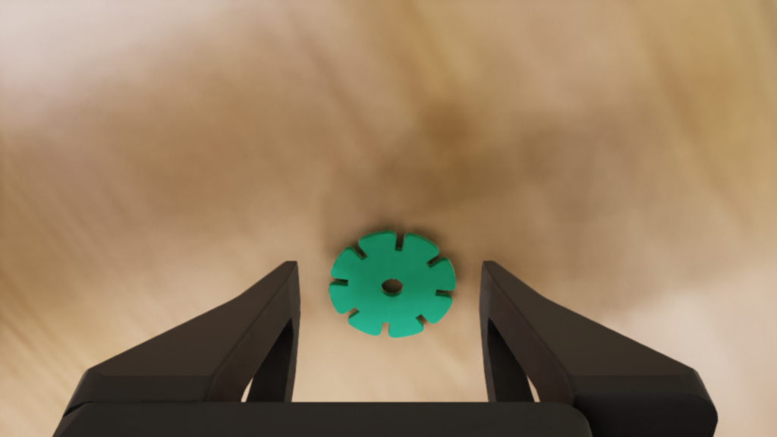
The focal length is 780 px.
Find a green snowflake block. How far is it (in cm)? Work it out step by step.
Position in the image: (382, 243)
Edges: (334, 277), (448, 290)
Size in the image = √((448 − 334)² + (290 − 277)²) = 115 px
Physical size ≈ 3.0 cm
Depth = focal length × physical size / size in the image = 780 × 3.0 / 115 = 20.3 cm
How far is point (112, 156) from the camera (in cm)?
18.7
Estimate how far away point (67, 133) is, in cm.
18.4
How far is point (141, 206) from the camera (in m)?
0.194
